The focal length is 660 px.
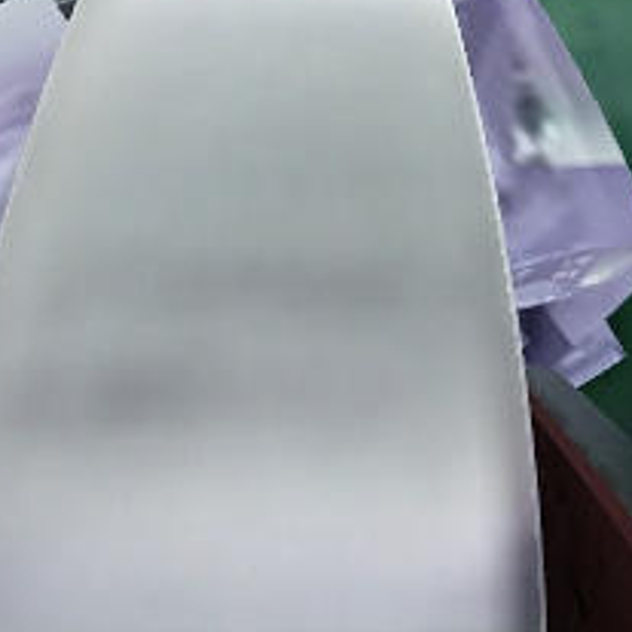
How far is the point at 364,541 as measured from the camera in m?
0.05

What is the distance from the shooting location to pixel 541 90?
192 mm

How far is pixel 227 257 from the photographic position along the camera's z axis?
58 millimetres

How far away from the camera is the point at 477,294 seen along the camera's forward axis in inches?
2.22

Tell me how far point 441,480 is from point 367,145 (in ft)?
0.11

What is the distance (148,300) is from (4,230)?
18 mm

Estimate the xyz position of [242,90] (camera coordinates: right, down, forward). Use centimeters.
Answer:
(-0.8, -2.5, 6.9)

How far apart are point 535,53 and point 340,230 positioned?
0.17 metres

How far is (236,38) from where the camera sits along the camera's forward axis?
0.07 m

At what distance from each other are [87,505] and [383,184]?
0.129 feet

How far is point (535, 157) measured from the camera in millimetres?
181

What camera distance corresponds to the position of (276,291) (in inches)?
2.22

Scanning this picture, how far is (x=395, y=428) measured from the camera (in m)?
0.05

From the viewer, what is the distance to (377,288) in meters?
0.06

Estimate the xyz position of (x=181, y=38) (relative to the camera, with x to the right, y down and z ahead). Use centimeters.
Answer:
(-1.6, -3.4, 7.4)

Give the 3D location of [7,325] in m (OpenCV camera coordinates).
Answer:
(-0.028, 0.000, 0.055)

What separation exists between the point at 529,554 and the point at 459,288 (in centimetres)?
2.3
